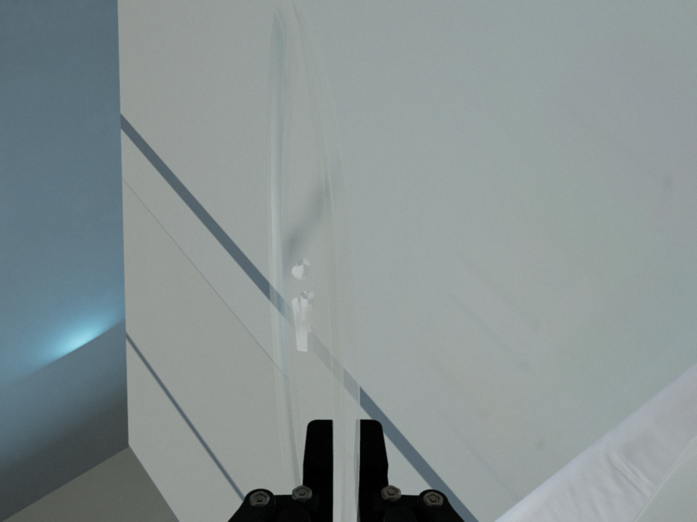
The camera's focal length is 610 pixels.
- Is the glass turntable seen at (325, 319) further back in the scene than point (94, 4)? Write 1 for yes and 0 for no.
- 0
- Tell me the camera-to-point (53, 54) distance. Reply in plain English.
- I'd estimate 1822 mm.
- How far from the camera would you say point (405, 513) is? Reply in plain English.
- Estimated at 147 mm.
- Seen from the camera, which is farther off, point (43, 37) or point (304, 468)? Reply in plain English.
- It would be point (43, 37).
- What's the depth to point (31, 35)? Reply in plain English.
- Roughly 1738 mm from the viewpoint.
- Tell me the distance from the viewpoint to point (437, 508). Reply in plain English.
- It's roughly 148 mm from the lens.
